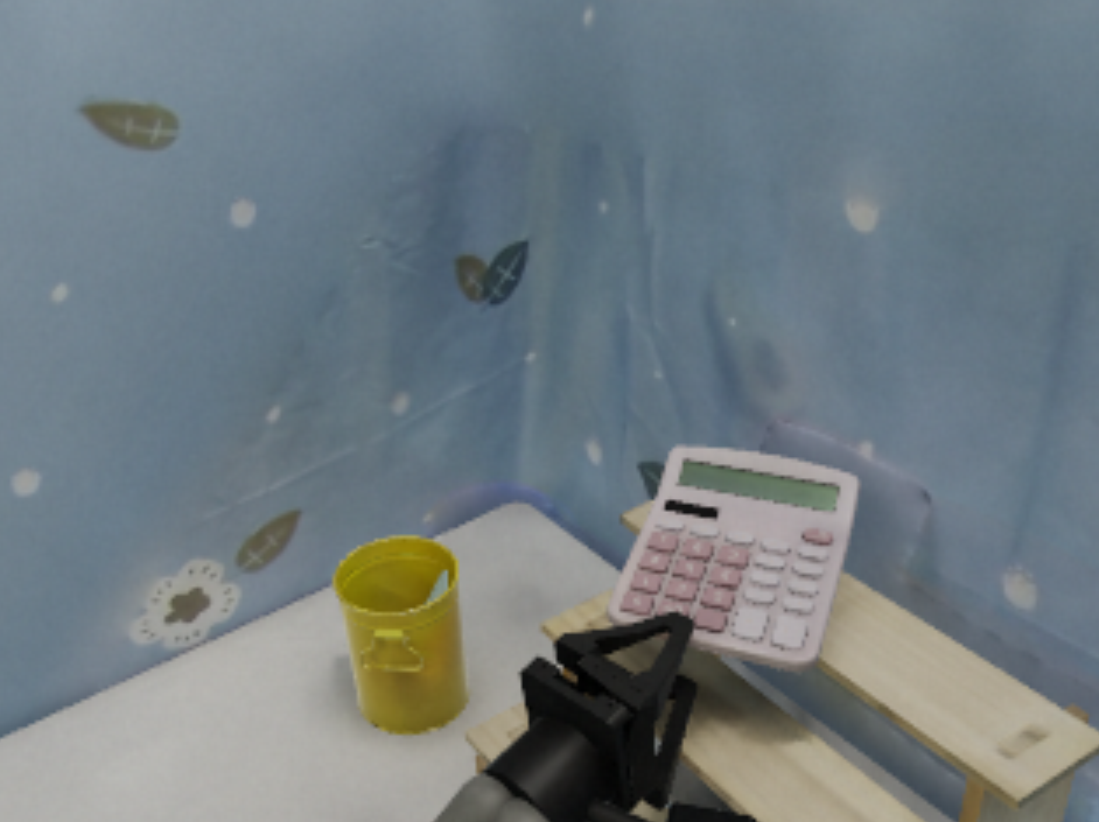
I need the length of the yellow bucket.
5.8 inches
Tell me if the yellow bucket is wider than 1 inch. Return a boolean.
true
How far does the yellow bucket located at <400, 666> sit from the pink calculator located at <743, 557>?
10.5 inches
